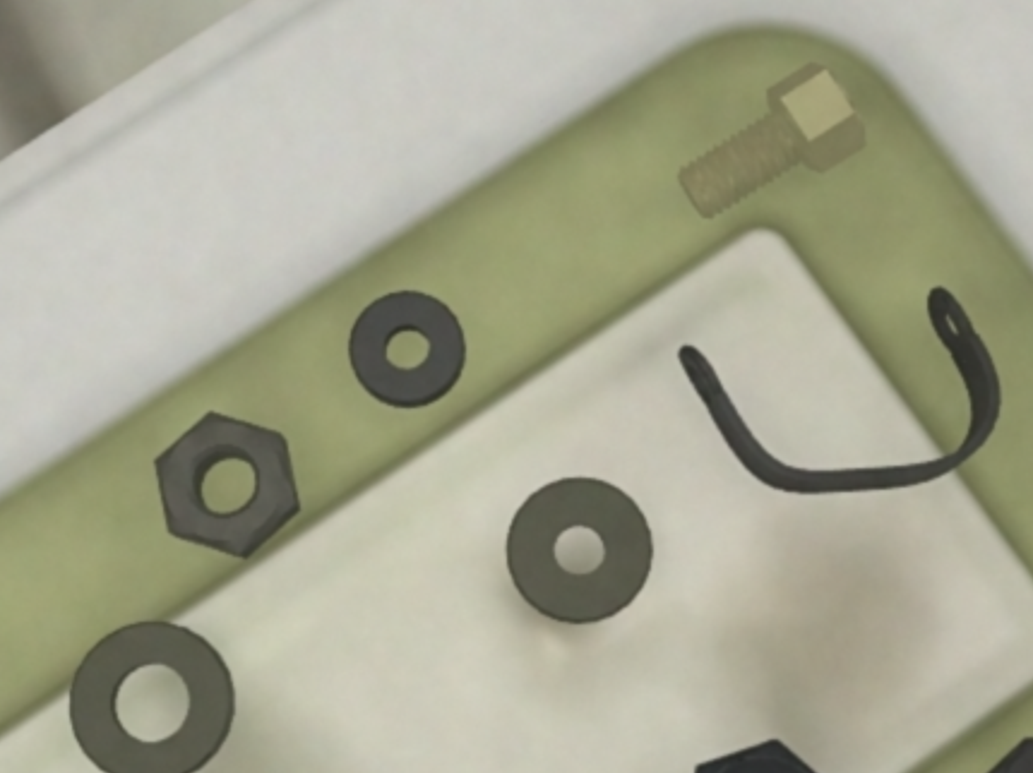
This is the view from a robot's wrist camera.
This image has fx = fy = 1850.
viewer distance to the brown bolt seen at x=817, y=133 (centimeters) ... 20
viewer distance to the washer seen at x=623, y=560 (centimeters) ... 20
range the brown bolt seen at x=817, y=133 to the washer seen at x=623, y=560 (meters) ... 0.05
